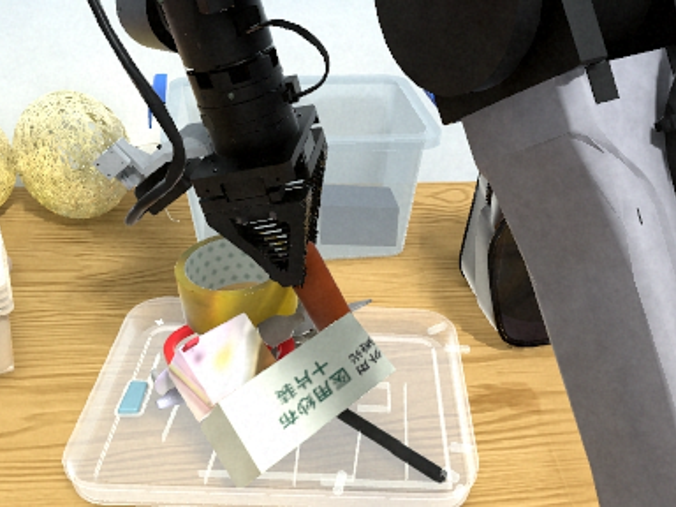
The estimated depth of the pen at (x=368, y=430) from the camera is 492 millimeters.
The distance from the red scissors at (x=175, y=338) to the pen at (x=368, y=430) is 160 millimeters.
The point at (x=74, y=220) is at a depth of 765 millimeters.
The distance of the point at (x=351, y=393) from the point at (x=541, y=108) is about 283 millimeters.
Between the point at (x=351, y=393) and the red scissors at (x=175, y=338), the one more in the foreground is the point at (x=351, y=393).
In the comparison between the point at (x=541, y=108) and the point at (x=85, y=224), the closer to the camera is the point at (x=541, y=108).
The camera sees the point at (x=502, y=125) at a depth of 215 millimeters.
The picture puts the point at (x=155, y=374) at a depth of 506 millimeters.
